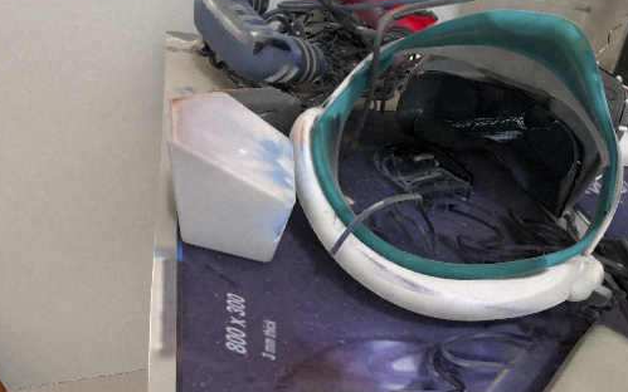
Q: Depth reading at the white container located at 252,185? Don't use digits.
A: two hundred forty-nine millimetres
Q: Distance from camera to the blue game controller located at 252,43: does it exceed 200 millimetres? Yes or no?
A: yes
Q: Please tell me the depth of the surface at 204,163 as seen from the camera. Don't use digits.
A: two hundred forty-eight millimetres
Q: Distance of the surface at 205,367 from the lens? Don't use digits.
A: two hundred thirty-two millimetres
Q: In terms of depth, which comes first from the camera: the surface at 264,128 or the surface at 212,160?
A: the surface at 212,160
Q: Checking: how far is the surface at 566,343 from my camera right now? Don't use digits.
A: two hundred sixty-three millimetres
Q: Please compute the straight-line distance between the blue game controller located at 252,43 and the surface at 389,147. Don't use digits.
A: one hundred fifty-one millimetres
